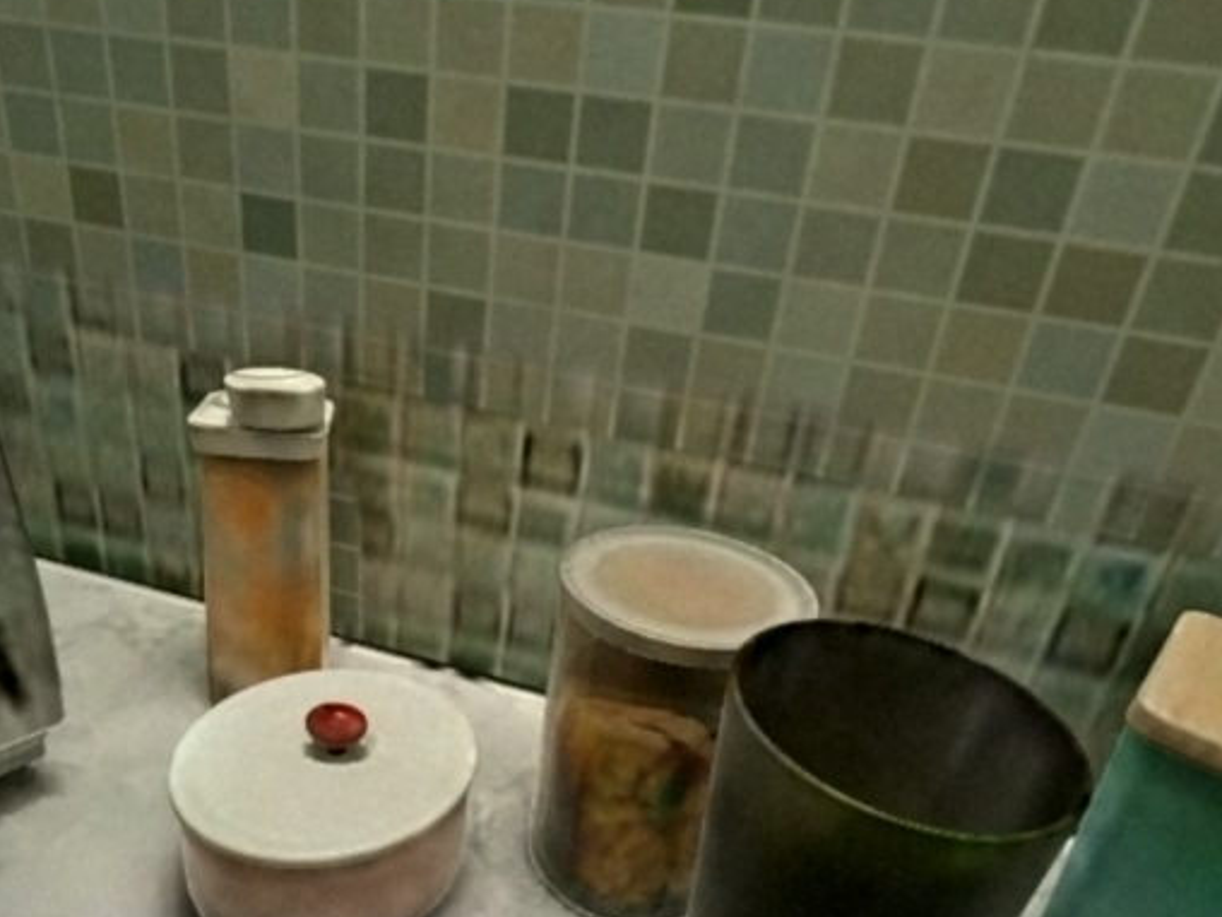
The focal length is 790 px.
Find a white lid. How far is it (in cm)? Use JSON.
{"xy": [347, 764], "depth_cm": 30.3}
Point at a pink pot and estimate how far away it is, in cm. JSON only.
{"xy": [316, 896], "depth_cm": 27.3}
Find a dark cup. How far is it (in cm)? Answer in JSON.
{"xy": [871, 785], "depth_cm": 26.4}
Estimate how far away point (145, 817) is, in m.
0.34
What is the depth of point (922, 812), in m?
0.25
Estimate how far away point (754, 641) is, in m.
0.23
